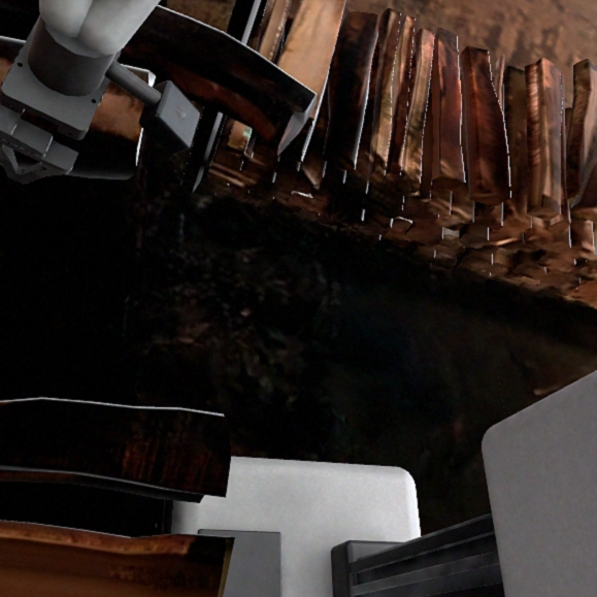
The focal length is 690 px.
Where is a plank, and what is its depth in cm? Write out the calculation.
Location: (538, 206)
Endpoints: (527, 139), (560, 138)
Apparent size = sqrt((560 - 527)^2 + (139 - 138)^2) = 33 px
Actual size ≈ 7.2 cm
Distance from the camera = focal length * actual size / apparent size = 690 * 7.2 / 33 = 150.5 cm
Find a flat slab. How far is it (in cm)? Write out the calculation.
Location: (108, 460)
Endpoints: (78, 484), (87, 401)
Apparent size = sqrt((87 - 78)^2 + (484 - 401)^2) = 83 px
Actual size ≈ 6.9 cm
Distance from the camera = focal length * actual size / apparent size = 690 * 6.9 / 83 = 57.4 cm
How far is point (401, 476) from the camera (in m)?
1.34
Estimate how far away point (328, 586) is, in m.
1.20
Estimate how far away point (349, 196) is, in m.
1.53
